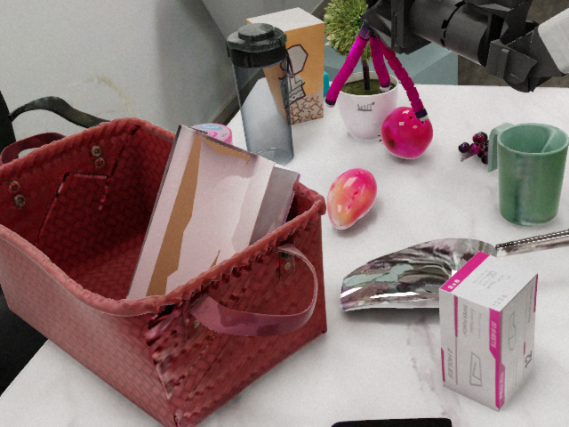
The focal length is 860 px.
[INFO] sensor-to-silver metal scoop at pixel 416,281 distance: 1.02 m
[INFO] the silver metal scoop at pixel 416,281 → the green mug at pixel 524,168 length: 0.20 m
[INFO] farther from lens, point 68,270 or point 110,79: point 110,79
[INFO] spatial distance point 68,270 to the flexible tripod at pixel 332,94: 0.41 m
